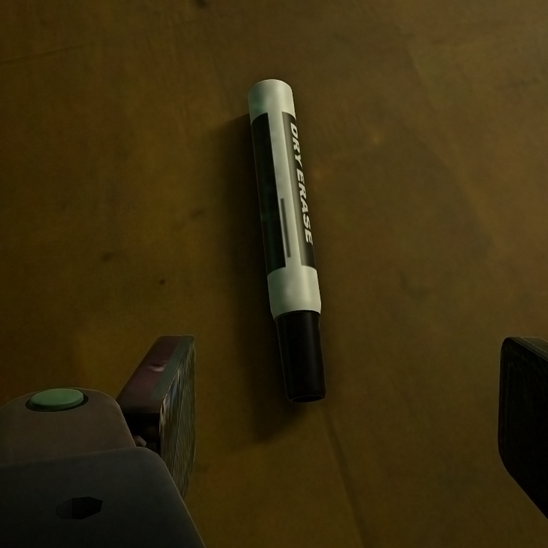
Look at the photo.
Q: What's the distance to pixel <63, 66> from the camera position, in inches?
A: ~10.5 inches.
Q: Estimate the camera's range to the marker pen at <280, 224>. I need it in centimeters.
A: ~22.2 centimeters.
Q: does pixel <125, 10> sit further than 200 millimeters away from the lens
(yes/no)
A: Yes.
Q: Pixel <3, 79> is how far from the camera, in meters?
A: ~0.263 meters.
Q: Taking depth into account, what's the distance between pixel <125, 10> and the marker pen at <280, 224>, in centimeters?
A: ~12.8 centimeters.
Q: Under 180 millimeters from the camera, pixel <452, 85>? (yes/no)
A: No.
